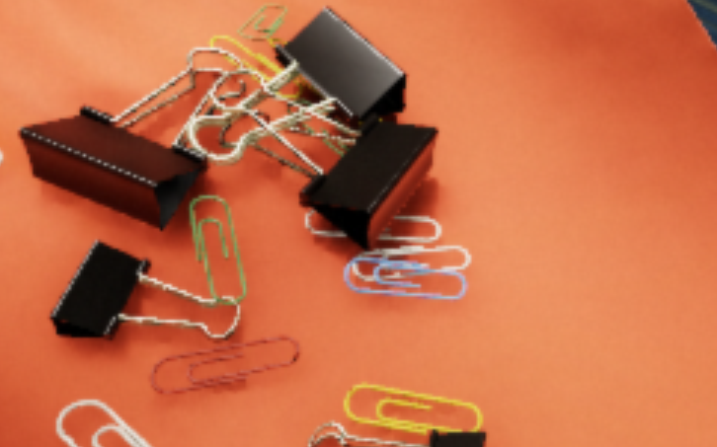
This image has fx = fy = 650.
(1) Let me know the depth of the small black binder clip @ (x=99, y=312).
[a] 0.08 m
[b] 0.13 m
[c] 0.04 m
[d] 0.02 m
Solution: [b] 0.13 m
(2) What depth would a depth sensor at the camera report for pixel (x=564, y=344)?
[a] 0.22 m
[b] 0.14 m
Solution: [b] 0.14 m
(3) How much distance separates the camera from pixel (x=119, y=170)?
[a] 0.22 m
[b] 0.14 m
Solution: [b] 0.14 m
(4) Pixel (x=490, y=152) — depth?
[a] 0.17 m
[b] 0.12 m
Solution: [a] 0.17 m
